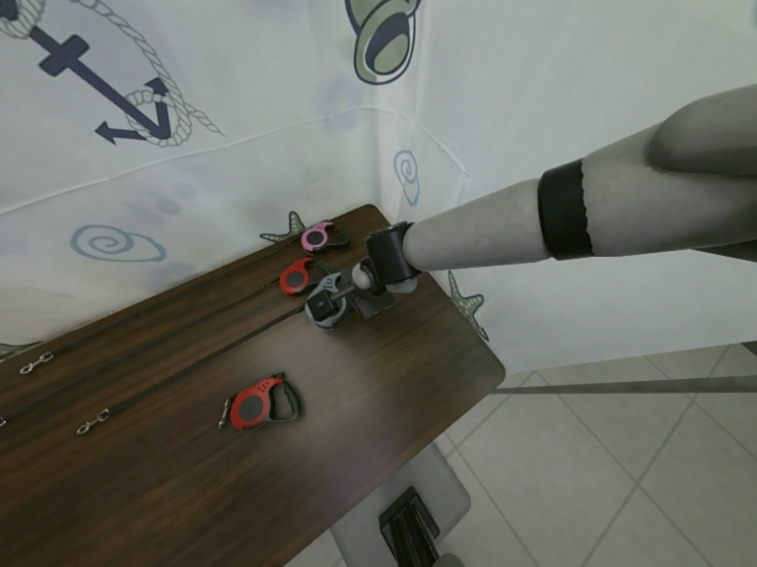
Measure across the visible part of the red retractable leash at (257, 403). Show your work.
Physical size ~ 14.6 cm
Endpoints: (223, 412), (298, 394)
Apparent size = sqrt((298 - 223)**2 + (412 - 394)**2) = 77 px
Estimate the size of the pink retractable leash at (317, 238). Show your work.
Physical size ~ 12.3 cm
Endpoints: (301, 243), (346, 231)
Apparent size = sqrt((346 - 301)**2 + (243 - 231)**2) = 47 px
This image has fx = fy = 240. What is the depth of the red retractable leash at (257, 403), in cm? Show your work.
Depth = focal length * physical size / apparent size = 240 * 14.6 / 77 = 45.5 cm
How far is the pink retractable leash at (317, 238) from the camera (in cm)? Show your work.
Depth = focal length * physical size / apparent size = 240 * 12.3 / 47 = 62.8 cm
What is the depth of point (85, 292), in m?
0.487
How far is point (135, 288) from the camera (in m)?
0.541
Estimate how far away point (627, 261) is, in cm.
26.0
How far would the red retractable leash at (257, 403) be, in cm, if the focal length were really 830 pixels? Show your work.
Depth = focal length * physical size / apparent size = 830 * 14.6 / 77 = 157.4 cm
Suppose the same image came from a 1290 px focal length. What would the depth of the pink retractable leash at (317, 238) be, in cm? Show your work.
Depth = focal length * physical size / apparent size = 1290 * 12.3 / 47 = 337.6 cm
